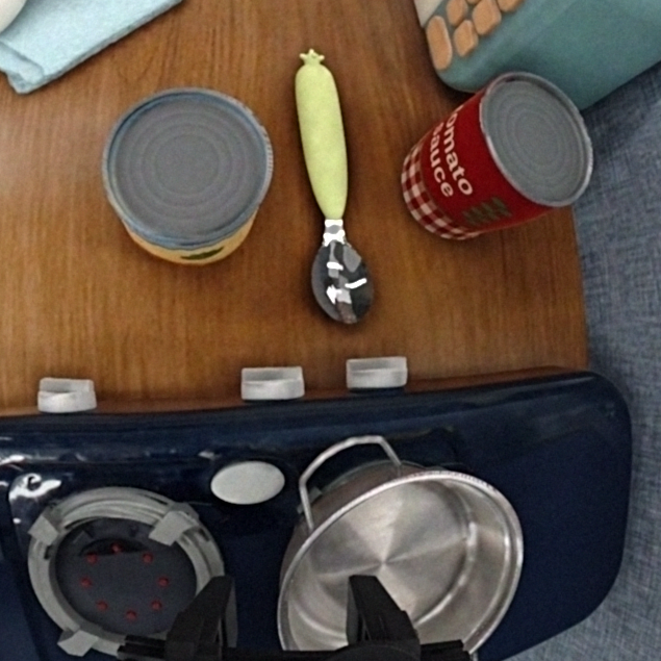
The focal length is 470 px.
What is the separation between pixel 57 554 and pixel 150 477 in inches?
2.19

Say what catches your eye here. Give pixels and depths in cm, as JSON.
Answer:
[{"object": "red tomato sauce can", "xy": [525, 117], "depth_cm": 18.2}, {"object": "spoon", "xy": [327, 166], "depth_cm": 22.2}]

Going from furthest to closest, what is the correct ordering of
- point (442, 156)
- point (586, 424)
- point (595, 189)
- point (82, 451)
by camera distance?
point (595, 189) > point (586, 424) > point (442, 156) > point (82, 451)

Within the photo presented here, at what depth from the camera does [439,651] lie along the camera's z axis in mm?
114

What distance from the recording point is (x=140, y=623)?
0.531 feet

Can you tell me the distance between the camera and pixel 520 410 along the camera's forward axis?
21.4 centimetres

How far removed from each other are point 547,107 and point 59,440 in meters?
0.256

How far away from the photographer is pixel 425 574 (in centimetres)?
18.8

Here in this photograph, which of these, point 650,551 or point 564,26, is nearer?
point 564,26

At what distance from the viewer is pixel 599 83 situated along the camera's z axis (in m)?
0.223

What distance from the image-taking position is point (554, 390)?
0.222 meters

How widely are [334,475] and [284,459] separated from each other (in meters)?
0.023

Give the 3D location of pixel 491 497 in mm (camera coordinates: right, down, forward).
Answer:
(61, 63, 163)

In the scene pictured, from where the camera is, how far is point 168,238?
0.161m

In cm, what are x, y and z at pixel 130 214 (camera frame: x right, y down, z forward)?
(-7.5, -4.3, 16.1)

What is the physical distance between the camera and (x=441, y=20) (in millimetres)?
233

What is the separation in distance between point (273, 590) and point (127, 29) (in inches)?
11.59

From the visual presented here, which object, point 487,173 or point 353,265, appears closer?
point 487,173
